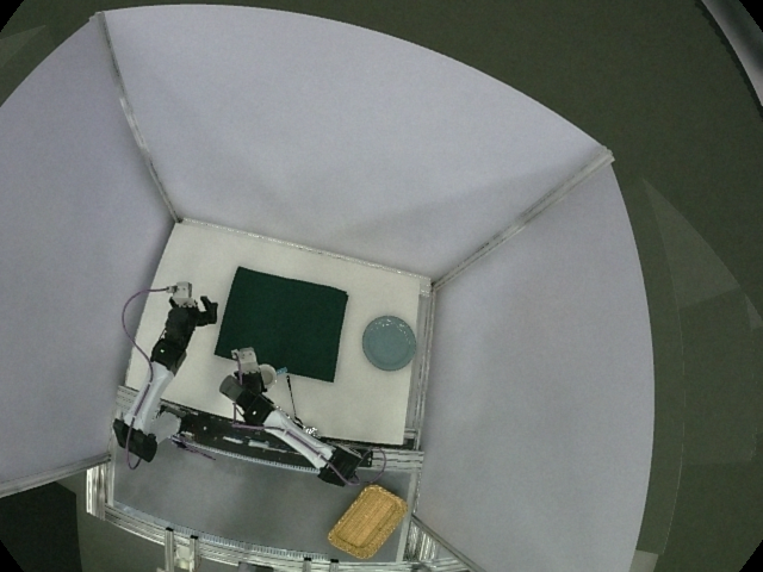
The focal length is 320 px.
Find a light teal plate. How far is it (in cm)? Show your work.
Location: (388, 334)
Endpoints: (389, 316), (389, 371)
Size in the image = 371 - 316 = 55 px
True size ≈ 22.0 cm
Distance from the camera = focal length · true size / size in the image = 320 · 22.0 / 55 = 128.0 cm
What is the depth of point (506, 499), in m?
0.635
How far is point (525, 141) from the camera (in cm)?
61.8
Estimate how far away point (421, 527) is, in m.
0.946
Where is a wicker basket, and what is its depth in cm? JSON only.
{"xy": [361, 524], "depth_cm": 96.4}
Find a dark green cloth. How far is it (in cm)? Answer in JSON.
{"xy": [296, 339], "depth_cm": 113.6}
